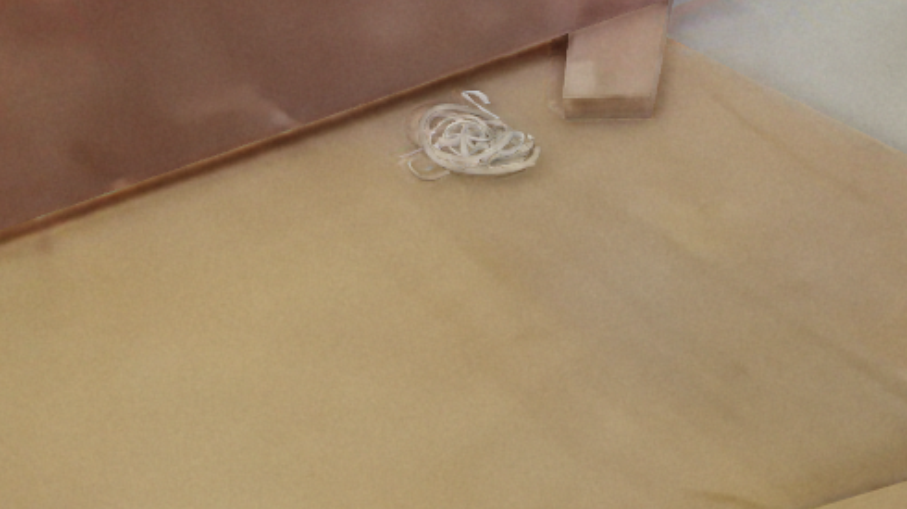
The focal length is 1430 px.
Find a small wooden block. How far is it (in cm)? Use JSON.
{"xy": [595, 74], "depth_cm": 90.7}
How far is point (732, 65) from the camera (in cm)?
94.8
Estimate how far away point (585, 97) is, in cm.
89.0
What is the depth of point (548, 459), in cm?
70.0
